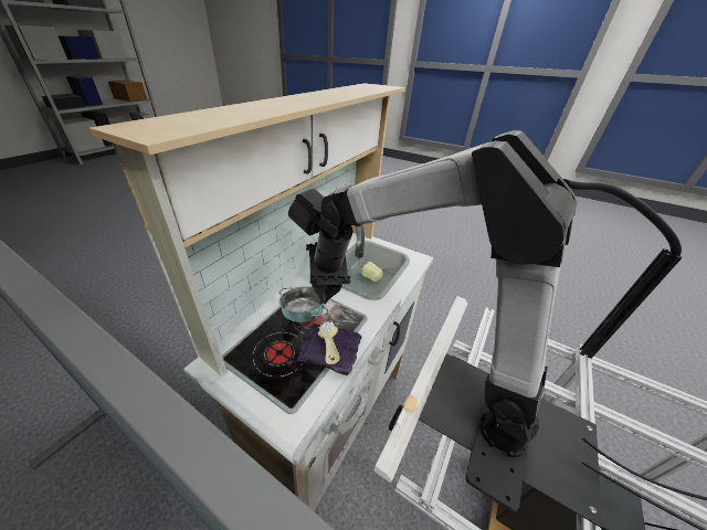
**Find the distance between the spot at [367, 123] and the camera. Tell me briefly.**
The distance from the camera to the spot at [367, 123] is 71.6 cm.

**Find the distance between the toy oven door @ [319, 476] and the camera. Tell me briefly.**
The distance from the camera to the toy oven door @ [319, 476] is 65.4 cm.

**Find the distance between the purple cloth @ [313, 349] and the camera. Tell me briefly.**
The distance from the camera to the purple cloth @ [313, 349] is 59.5 cm.

